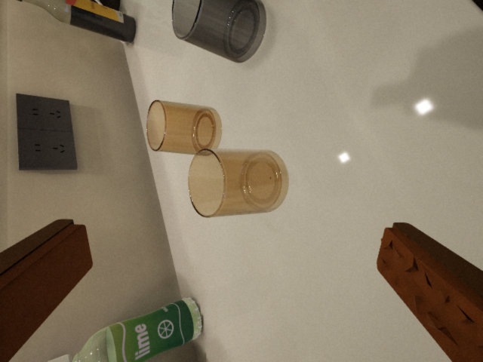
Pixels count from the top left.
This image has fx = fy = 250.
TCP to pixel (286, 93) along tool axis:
24.6 cm.
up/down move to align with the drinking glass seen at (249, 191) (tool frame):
5.0 cm down.
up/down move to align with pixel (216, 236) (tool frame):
17.3 cm down.
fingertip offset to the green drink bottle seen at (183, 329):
9.3 cm left, then 32.9 cm down, then 26.6 cm forward.
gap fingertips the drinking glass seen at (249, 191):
18.3 cm.
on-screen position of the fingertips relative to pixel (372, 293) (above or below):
Above.
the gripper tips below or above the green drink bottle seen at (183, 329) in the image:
Above.
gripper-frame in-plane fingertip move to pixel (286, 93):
5.4 cm right, then 4.3 cm up.
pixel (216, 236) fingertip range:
34.9 cm.
